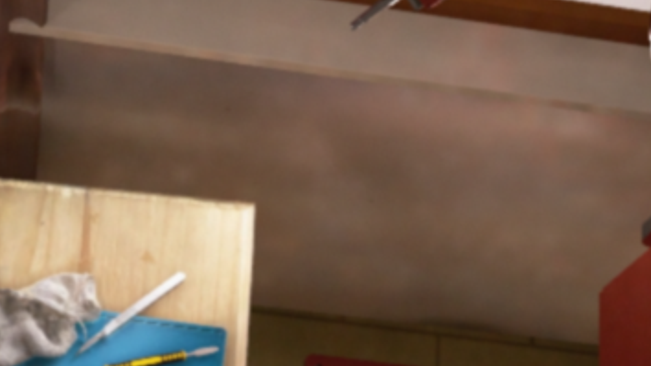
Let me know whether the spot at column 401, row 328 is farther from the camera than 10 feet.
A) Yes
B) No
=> B
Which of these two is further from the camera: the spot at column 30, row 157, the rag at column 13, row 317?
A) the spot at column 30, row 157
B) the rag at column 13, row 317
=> A
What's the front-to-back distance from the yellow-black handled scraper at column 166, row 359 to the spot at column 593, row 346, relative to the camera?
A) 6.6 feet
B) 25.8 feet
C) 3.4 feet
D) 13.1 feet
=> C
